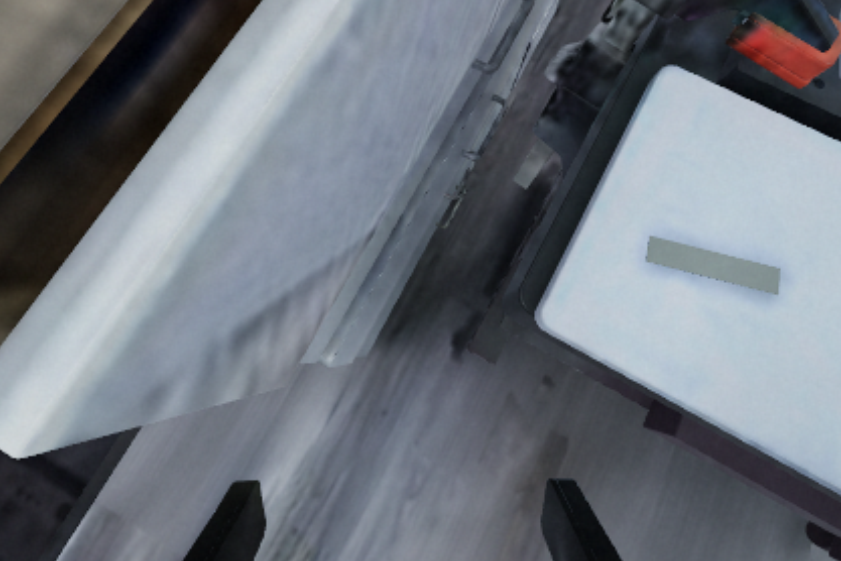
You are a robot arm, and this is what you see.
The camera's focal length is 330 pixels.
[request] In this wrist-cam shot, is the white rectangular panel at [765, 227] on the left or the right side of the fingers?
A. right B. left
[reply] A. right
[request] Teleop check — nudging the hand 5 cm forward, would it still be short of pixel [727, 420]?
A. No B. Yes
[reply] A. No
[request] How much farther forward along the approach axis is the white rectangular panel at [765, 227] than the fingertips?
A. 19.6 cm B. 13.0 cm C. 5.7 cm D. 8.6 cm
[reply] C. 5.7 cm
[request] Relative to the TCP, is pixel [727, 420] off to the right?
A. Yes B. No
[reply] A. Yes
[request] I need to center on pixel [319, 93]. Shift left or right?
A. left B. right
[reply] A. left
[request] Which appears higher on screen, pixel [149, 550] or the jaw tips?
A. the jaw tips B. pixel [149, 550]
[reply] A. the jaw tips
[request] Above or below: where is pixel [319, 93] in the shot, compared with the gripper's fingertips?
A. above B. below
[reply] A. above
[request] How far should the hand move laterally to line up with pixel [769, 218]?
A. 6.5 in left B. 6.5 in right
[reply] B. 6.5 in right
